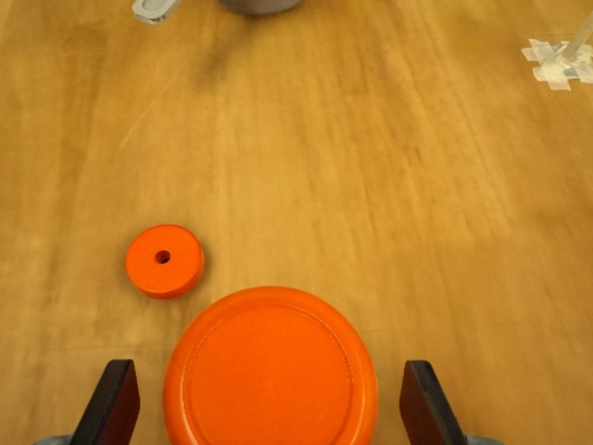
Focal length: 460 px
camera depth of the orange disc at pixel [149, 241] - 0.220 m
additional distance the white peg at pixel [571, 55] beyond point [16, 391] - 0.109 m
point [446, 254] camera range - 0.235 m
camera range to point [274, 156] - 0.263 m
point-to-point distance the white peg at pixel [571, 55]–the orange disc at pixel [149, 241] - 0.286 m
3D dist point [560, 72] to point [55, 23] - 0.345 m
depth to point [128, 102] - 0.280 m
